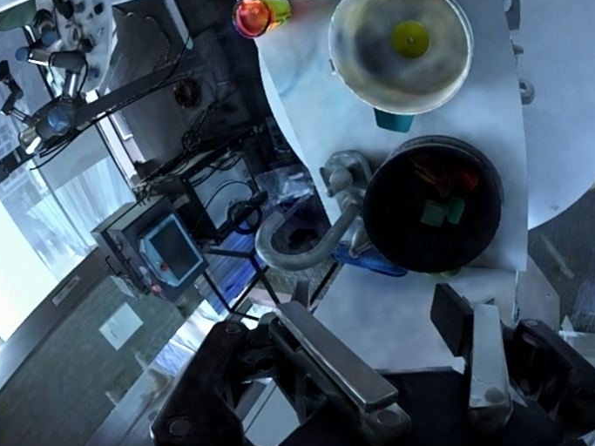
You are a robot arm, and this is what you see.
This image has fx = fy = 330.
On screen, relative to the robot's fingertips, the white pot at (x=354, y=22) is higher.
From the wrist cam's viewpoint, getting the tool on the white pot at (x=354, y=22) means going up.
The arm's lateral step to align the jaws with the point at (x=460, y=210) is 15.5 cm to the right.
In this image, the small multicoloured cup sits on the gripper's left.
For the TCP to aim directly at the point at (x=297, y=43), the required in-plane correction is 5.1 cm to the left and 19.5 cm up.
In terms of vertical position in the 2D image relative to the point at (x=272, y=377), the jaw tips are further up.
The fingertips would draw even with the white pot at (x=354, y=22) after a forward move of 17.4 cm.
